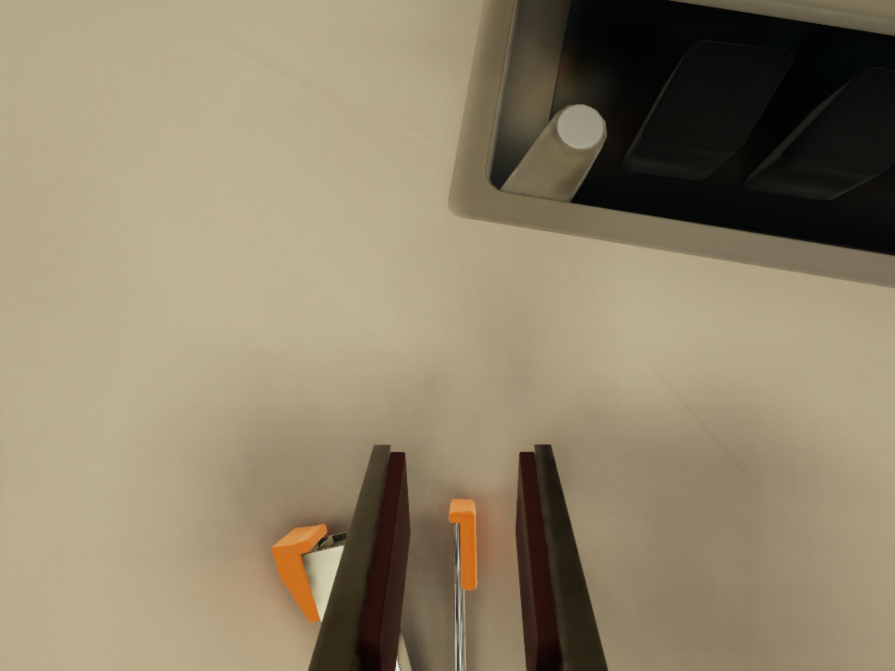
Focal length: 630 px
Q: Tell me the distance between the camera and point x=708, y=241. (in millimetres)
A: 177 mm.
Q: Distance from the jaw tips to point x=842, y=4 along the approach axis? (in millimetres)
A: 41 mm.
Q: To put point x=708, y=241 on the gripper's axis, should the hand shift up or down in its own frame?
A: Up.
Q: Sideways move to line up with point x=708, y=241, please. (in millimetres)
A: Right: 69 mm.
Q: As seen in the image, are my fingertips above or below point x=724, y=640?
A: Above.
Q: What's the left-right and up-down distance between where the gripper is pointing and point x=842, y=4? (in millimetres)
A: Right: 76 mm, then up: 91 mm.
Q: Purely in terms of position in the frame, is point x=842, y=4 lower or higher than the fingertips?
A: Higher.
